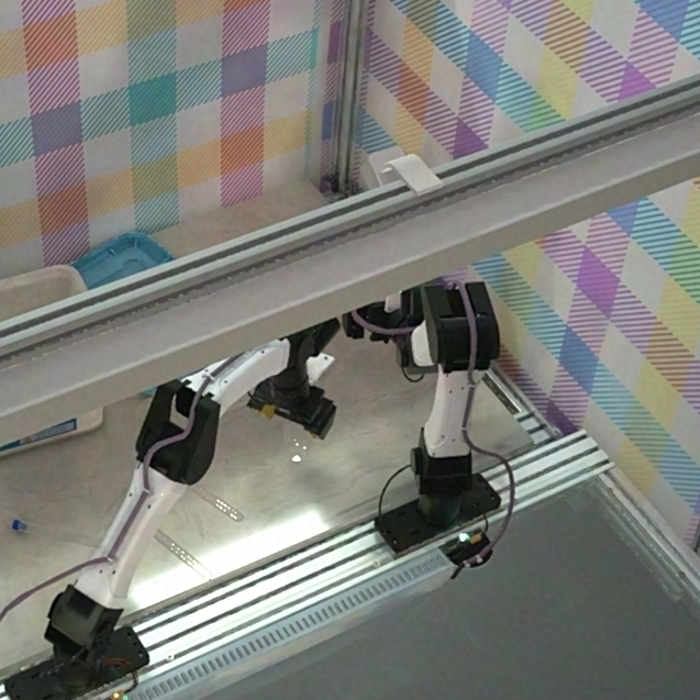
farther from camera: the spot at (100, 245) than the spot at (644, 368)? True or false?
true
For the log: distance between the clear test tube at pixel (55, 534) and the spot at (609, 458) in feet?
2.9 feet
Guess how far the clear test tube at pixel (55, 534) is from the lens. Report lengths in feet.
8.6 feet
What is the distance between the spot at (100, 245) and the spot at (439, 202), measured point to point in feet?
4.6 feet
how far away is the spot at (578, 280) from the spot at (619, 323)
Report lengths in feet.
0.3 feet
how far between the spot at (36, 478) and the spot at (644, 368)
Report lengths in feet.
3.1 feet
